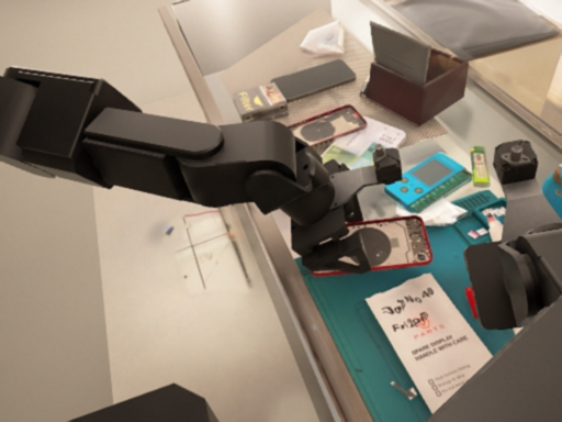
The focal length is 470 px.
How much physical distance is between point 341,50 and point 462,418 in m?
0.90

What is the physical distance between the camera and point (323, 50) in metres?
0.98

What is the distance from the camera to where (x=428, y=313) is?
0.55 meters

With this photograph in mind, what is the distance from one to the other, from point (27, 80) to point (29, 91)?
0.042 feet

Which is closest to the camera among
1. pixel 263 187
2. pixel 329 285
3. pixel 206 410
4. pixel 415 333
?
pixel 263 187

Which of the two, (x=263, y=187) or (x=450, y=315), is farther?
(x=450, y=315)

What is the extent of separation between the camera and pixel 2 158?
0.54 meters

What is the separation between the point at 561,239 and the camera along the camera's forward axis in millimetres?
267

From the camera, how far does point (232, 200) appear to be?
47.1cm

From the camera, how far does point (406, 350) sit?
0.52 m

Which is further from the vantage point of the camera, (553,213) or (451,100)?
(451,100)

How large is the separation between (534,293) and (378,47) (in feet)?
1.90

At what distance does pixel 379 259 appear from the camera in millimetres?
564

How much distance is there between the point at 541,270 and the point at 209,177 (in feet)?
0.95

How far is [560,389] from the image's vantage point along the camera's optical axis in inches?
6.86

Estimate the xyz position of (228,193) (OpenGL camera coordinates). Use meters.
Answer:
(-0.051, 0.017, -0.463)

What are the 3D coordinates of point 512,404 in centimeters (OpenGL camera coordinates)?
(8.5, -7.1, -17.4)
